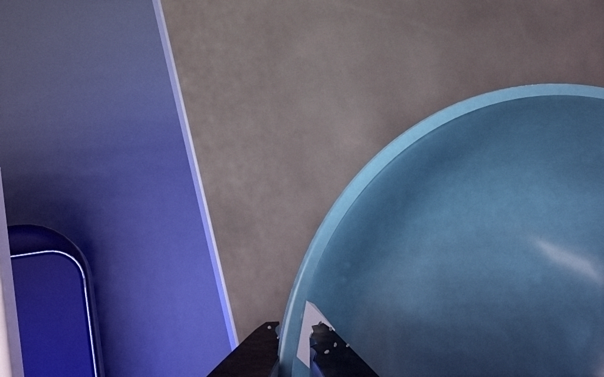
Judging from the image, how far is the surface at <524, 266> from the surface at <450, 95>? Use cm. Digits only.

5.2

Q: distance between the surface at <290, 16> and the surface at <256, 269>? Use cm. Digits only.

7.1

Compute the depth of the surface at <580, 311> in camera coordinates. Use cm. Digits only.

18.1

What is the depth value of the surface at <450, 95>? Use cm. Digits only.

19.5

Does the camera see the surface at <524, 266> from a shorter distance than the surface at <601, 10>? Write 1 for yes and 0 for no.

1

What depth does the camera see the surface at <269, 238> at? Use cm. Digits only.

17.9

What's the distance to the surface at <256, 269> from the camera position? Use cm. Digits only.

17.7

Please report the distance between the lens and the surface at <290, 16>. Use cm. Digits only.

19.1

